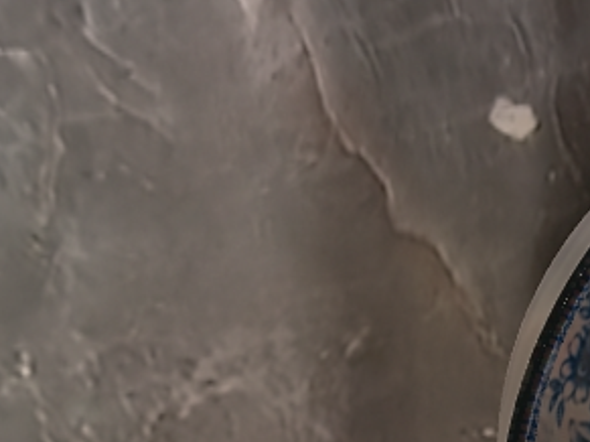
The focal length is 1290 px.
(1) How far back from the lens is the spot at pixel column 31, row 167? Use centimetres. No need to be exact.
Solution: ~21 centimetres.
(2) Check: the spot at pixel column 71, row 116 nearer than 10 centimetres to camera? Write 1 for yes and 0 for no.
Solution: 0
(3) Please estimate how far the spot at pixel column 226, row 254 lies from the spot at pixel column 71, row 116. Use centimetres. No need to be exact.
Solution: ~3 centimetres.
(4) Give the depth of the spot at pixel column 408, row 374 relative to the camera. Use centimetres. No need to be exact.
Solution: ~22 centimetres.
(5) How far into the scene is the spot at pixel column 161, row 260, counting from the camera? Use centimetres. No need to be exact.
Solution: ~21 centimetres.
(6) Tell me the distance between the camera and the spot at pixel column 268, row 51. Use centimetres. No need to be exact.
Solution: ~21 centimetres.
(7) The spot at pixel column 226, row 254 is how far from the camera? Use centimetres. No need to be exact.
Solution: ~21 centimetres.
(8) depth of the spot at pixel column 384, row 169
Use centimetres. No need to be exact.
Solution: ~21 centimetres.
